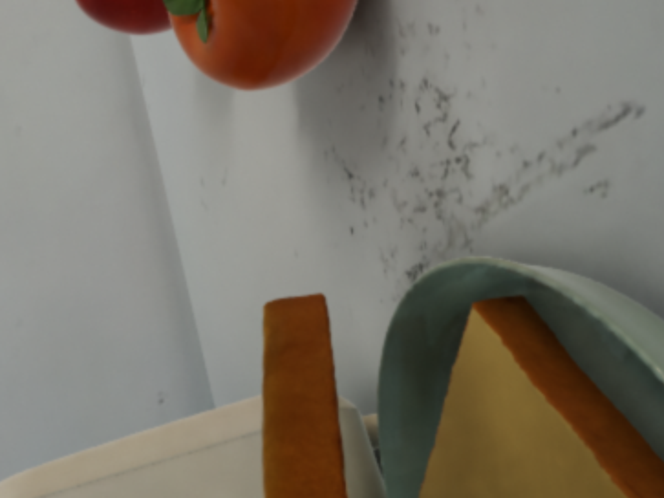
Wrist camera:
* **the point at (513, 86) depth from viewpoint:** 225 millimetres
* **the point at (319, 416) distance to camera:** 182 millimetres
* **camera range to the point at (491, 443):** 232 millimetres
